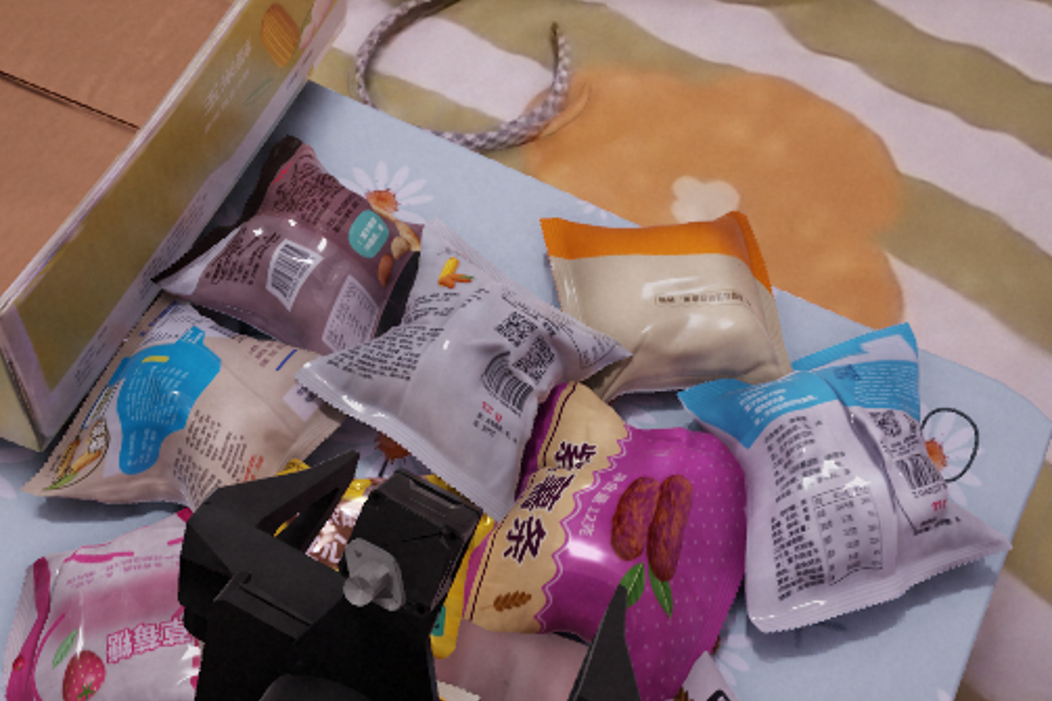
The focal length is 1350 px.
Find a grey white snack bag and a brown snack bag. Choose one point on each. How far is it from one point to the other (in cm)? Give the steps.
Grey white snack bag: at (477, 348), depth: about 57.3 cm
Brown snack bag: at (300, 241), depth: about 62.8 cm
Gap in the image plane: about 9.2 cm
Depth gap = 62.8 - 57.3 = 5.5 cm
Distance = sqrt(gap in the image plane^2 + depth gap^2) = sqrt(9.2^2 + 5.5^2) = 10.7 cm
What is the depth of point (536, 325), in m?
0.584
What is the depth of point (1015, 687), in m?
0.800
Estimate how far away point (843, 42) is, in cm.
100.9
